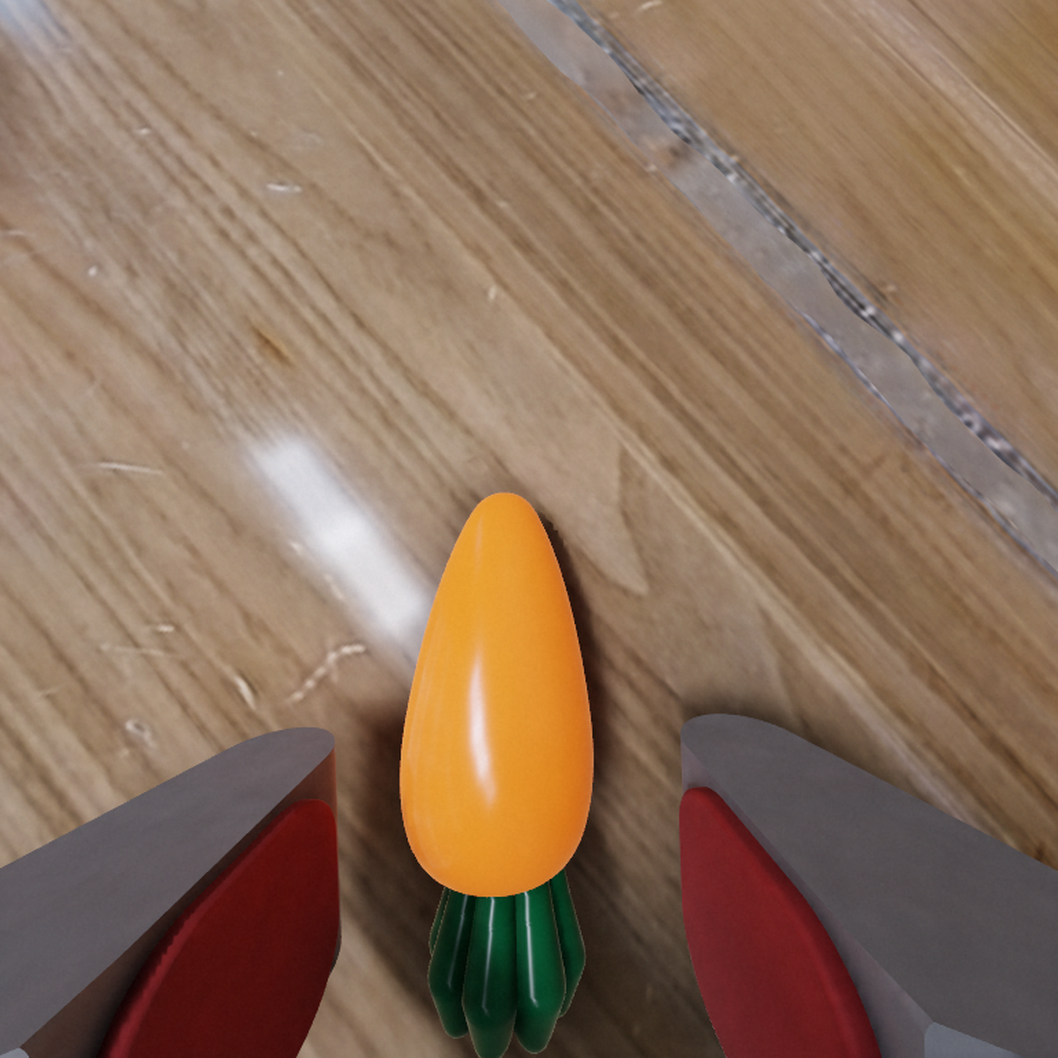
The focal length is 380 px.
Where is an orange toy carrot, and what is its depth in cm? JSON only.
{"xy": [489, 796], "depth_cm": 5.7}
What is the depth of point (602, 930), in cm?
8.9
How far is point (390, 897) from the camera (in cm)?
8.8
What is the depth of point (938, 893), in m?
0.036
